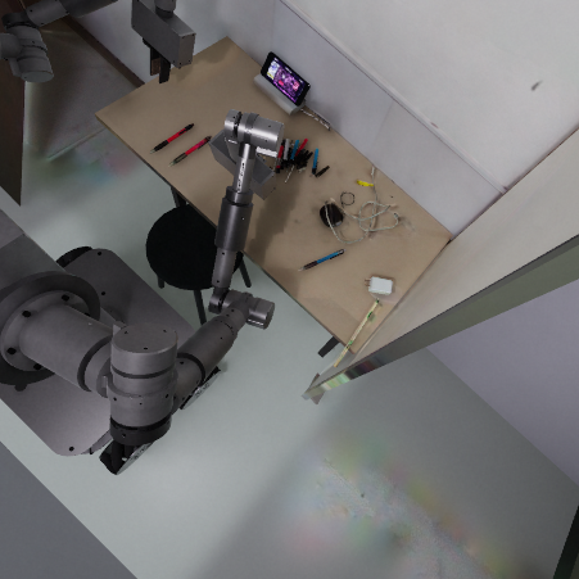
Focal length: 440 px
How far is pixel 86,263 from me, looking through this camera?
The camera is 157.9 centimetres from pixel 86,263.
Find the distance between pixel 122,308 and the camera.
I'd say 154.8 centimetres.
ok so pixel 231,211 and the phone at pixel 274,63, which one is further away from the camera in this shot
The farther one is the phone at pixel 274,63.
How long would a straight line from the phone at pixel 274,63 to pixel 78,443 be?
Around 121.9 centimetres.
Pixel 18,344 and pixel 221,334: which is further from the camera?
The farther one is pixel 221,334.
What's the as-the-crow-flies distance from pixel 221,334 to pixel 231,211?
Just about 22.9 centimetres.
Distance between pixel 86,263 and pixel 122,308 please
That's roughly 19.5 centimetres.
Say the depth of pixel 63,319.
Looks like 66.3 centimetres.
